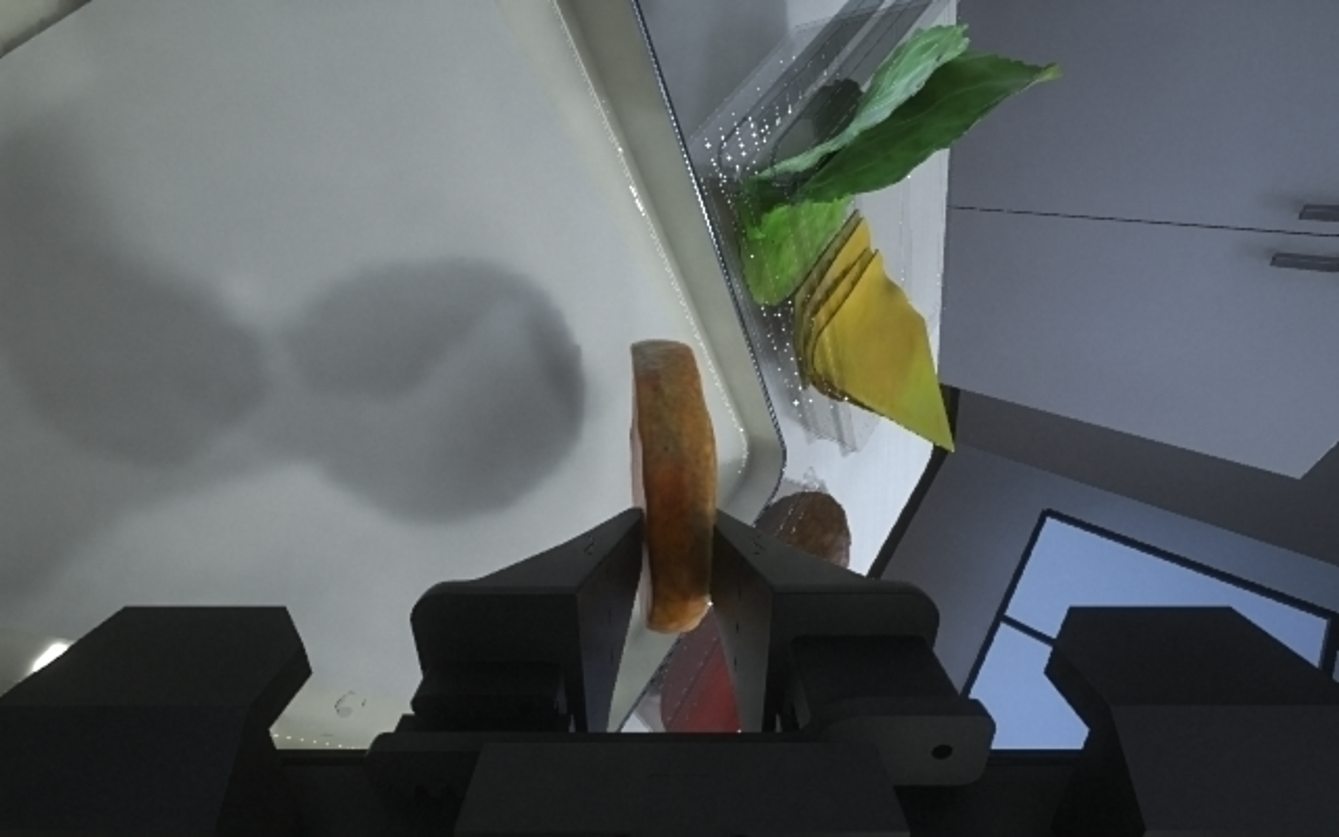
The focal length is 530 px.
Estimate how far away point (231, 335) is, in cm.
13.7
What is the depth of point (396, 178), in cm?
15.4
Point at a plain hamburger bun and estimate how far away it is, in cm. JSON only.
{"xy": [672, 557], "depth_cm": 13.5}
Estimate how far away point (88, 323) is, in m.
0.12
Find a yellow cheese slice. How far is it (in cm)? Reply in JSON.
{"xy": [892, 335], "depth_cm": 34.0}
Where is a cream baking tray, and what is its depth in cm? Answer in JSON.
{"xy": [653, 210], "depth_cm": 22.8}
